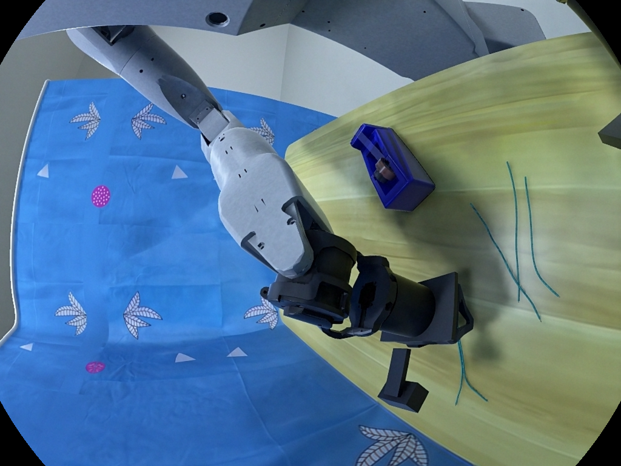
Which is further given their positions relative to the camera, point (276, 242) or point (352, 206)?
point (352, 206)

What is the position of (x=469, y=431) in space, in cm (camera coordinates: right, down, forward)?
(23.1, 28.8, 21.6)

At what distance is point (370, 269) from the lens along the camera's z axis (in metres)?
0.23

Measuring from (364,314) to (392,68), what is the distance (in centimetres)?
45.2

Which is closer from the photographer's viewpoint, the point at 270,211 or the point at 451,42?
the point at 270,211

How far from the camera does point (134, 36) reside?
0.837 ft

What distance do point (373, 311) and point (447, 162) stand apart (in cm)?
23.9

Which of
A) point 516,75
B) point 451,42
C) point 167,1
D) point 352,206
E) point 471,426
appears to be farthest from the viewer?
point 352,206

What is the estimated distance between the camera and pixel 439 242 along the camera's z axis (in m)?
0.31

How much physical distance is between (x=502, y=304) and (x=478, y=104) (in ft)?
0.85

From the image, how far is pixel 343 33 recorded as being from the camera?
30.2 cm

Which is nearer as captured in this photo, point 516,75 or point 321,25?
point 516,75

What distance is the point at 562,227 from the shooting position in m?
0.16

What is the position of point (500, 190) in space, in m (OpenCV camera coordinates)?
(0.229, -0.052, 0.229)

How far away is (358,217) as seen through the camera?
1.539ft

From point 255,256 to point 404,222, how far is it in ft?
0.83

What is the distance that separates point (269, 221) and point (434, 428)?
408 millimetres

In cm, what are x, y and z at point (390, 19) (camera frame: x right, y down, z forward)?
(12.0, -32.1, 25.1)

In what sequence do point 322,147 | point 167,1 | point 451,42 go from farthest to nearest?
1. point 322,147
2. point 451,42
3. point 167,1

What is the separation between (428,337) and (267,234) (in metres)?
0.18

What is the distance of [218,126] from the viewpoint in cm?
43.7

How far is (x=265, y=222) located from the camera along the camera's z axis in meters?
0.19

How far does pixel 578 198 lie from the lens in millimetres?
140
